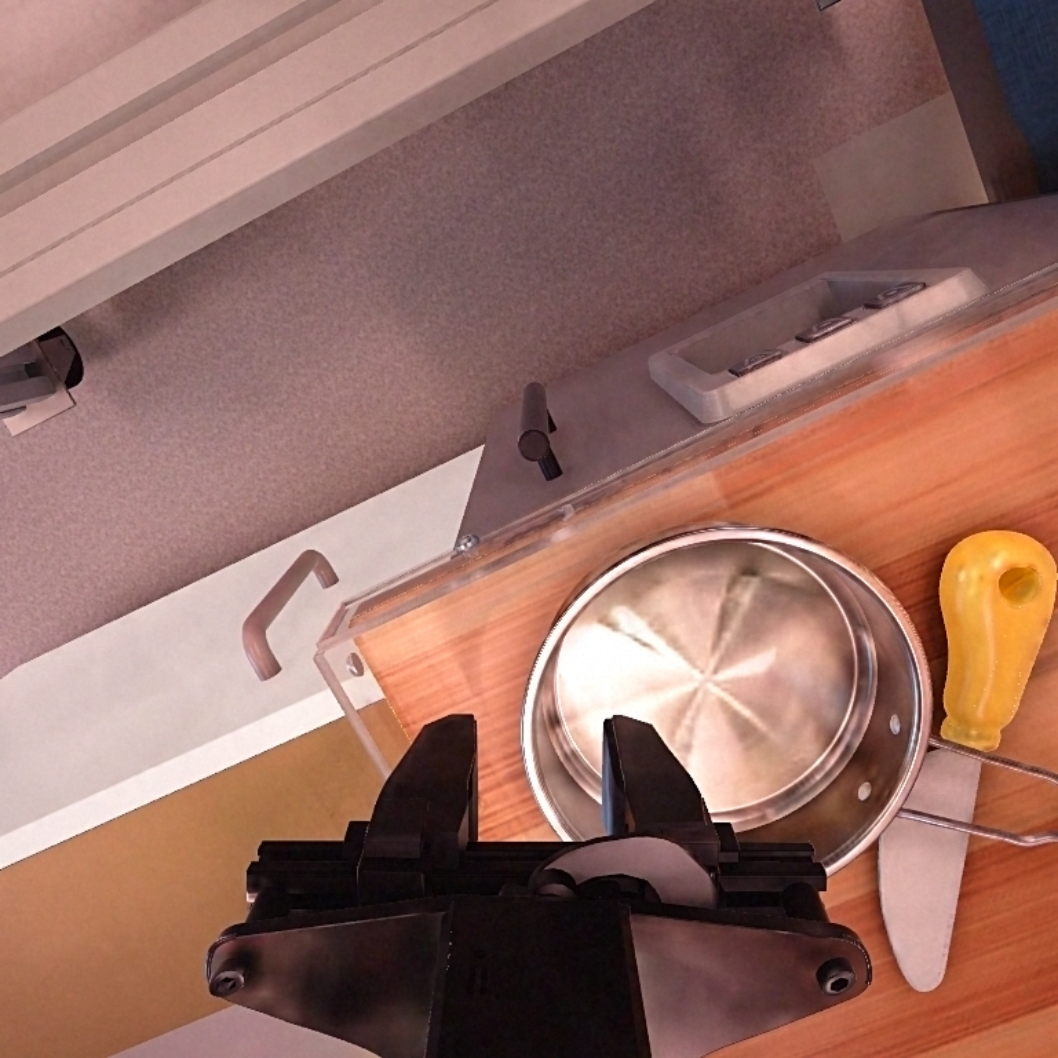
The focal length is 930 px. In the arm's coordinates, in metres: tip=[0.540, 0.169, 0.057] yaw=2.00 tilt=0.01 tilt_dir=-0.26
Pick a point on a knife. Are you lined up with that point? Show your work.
Knife: pixel (1013, 586)
Going straight down, the gripper lands at: (537, 721)
Gap right in the picture ≈ 0.117 m
Gap up in the picture ≈ 0.029 m
Picture right, in the arm's axes = (cos(yaw), sin(yaw)) = (cos(2.00), sin(2.00)) = (-0.416, 0.909)
Picture up, in the arm's axes = (-sin(yaw), cos(yaw)) = (-0.909, -0.416)
Move = gap right × picture right + gap up × picture up = 0.117 × (-0.416, 0.909) + 0.029 × (-0.909, -0.416) = (-0.075, 0.094) m
Goal = tip + move = (0.540, 0.169) + (-0.075, 0.094) = (0.465, 0.263) m
Length of the move = √((-0.075)² + 0.094²) = 0.120 m
Lined up (within 0.02 m)? 0.120 ≥ 0.02, so no
